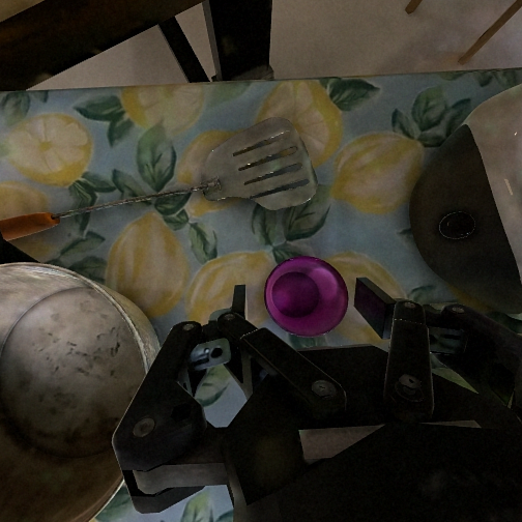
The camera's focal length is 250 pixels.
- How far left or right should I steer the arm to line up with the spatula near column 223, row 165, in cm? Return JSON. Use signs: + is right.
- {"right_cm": -5.5}
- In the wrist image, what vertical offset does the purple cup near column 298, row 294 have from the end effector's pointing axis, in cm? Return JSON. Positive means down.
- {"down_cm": 1.7}
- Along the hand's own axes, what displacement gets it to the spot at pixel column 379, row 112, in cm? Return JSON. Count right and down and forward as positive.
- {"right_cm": 8.3, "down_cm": -12.8, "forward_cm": 9.2}
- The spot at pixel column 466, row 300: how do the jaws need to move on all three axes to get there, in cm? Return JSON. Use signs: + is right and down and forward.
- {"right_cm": 14.3, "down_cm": 2.2, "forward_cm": 2.0}
